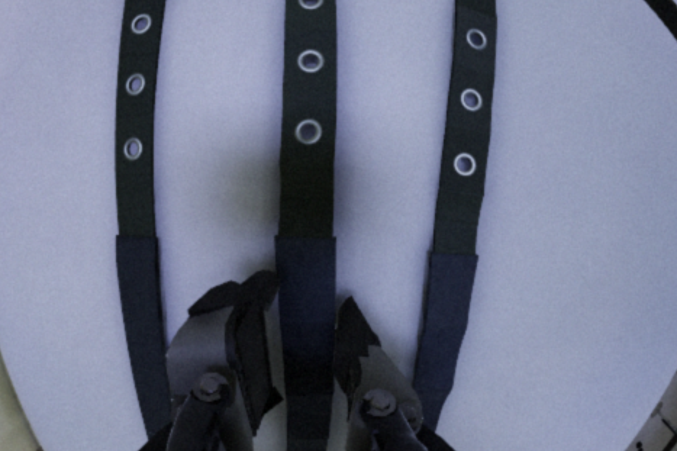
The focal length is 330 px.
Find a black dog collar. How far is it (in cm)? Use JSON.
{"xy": [302, 100], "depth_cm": 10.5}
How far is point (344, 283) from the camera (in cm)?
14.0
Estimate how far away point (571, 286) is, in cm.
14.0
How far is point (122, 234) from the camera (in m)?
0.13
